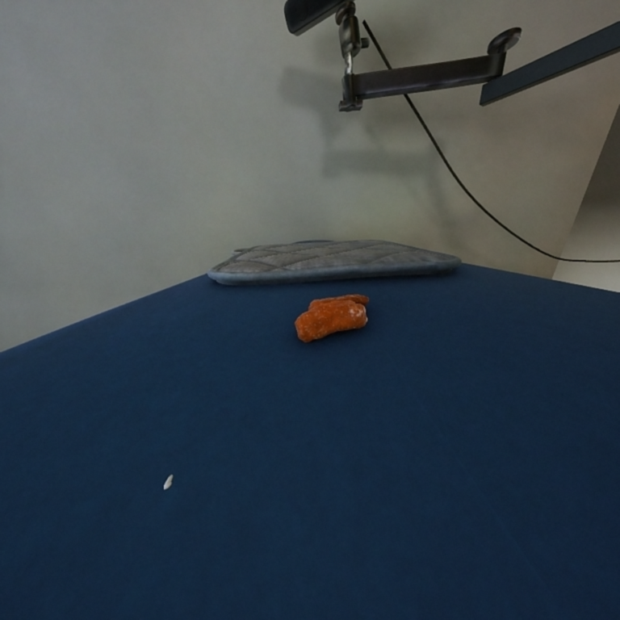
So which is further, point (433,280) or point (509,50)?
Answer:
point (509,50)
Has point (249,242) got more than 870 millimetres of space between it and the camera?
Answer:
No.
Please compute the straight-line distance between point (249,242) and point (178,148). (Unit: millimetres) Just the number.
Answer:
212
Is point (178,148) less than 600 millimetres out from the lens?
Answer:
Yes.
